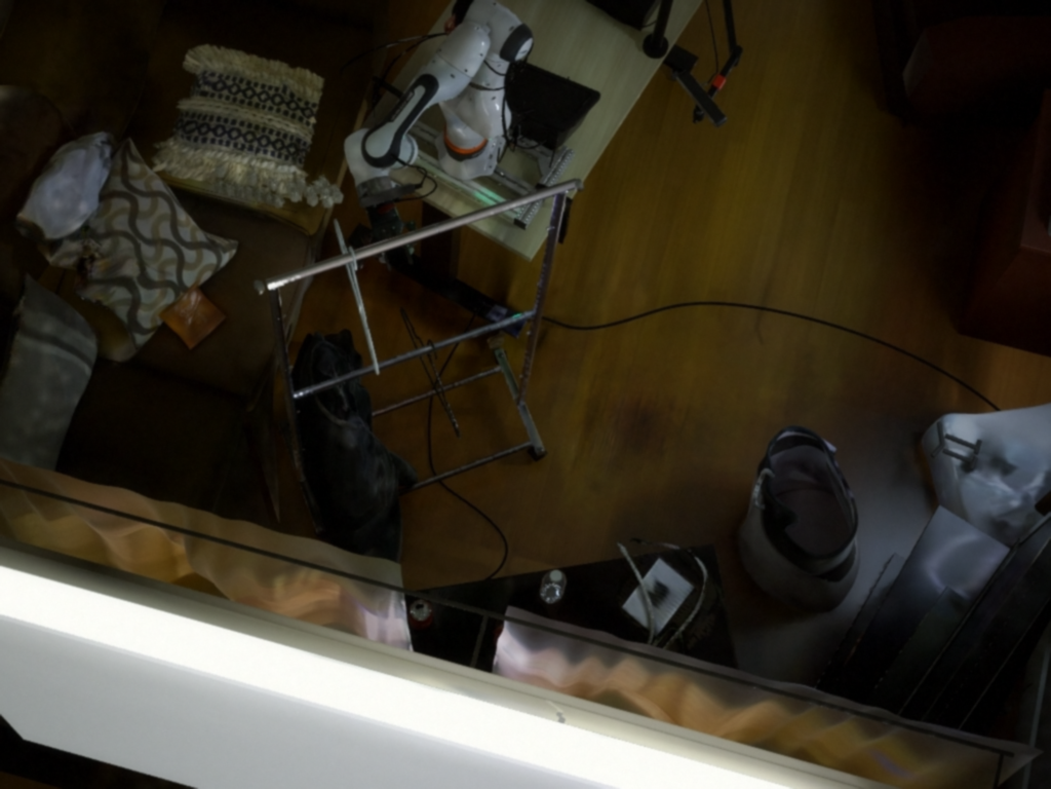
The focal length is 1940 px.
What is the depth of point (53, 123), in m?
5.40
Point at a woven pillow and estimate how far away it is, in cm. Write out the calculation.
Pixel: (258, 89)
Edges: (240, 198), (277, 59)
Size in pixels = √((277 - 240)² + (198 - 59)²) = 144 px
Actual size ≈ 44.3 cm
Depth = focal length · actual size / size in pixels = 1940 · 44.3 / 144 = 596.8 cm
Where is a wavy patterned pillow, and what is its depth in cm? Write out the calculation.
Pixel: (127, 247)
Edges: (82, 297), (176, 199)
Size in pixels = √((176 - 82)² + (297 - 199)²) = 136 px
Actual size ≈ 38.5 cm
Depth = focal length · actual size / size in pixels = 1940 · 38.5 / 136 = 549.2 cm
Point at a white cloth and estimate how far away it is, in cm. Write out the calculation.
Pixel: (65, 203)
Edges: (42, 168), (98, 205)
Size in pixels = √((98 - 42)² + (205 - 168)²) = 67 px
Actual size ≈ 18.1 cm
Depth = focal length · actual size / size in pixels = 1940 · 18.1 / 67 = 524.1 cm
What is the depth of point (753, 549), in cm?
579.8
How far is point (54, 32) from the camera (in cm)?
539.2
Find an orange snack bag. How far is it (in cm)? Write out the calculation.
Pixel: (193, 312)
Edges: (175, 299), (209, 333)
Size in pixels = √((209 - 175)² + (333 - 299)²) = 48 px
Actual size ≈ 13.6 cm
Depth = focal length · actual size / size in pixels = 1940 · 13.6 / 48 = 549.7 cm
